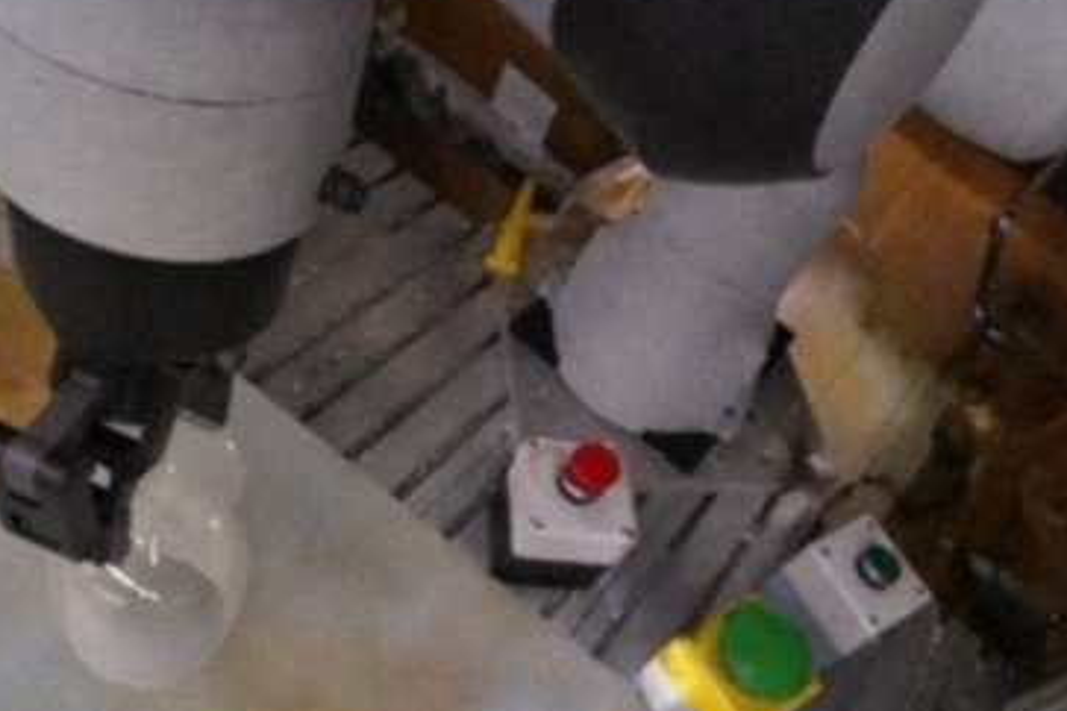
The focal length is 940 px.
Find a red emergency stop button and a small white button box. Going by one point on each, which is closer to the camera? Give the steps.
Red emergency stop button: at (554, 506), depth ≈ 55.6 cm
Small white button box: at (853, 565), depth ≈ 61.5 cm
Depths: 55.6 < 61.5
Answer: red emergency stop button
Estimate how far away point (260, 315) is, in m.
0.267
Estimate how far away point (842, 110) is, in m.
0.186
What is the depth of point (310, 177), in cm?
22.6
